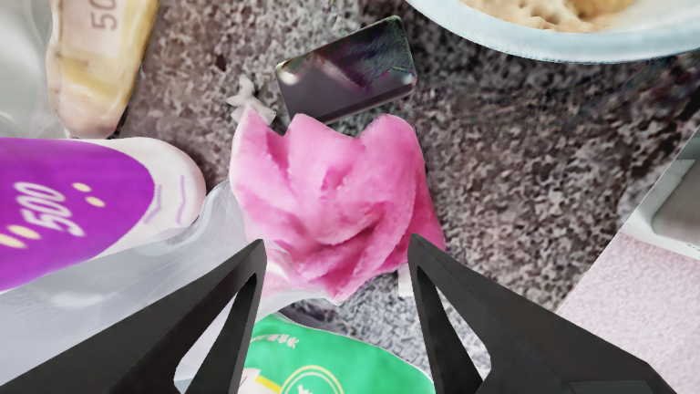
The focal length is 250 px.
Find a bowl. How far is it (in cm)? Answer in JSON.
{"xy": [674, 28], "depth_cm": 10.6}
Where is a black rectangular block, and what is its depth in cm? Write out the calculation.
Location: (362, 67)
Edges: (282, 97), (410, 52)
Size in pixels = sqrt((410 - 282)^2 + (97 - 52)^2) = 136 px
Real size ≈ 10.6 cm
Depth = focal length * real size / size in pixels = 250 * 10.6 / 136 = 19.5 cm
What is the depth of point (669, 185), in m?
0.63
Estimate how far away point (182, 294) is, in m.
0.07
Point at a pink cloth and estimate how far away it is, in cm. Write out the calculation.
Location: (359, 212)
Edges: (239, 202), (434, 213)
Size in pixels = sqrt((434 - 239)^2 + (213 - 202)^2) = 195 px
Real size ≈ 16.9 cm
Depth = focal length * real size / size in pixels = 250 * 16.9 / 195 = 21.7 cm
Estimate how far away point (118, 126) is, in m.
0.27
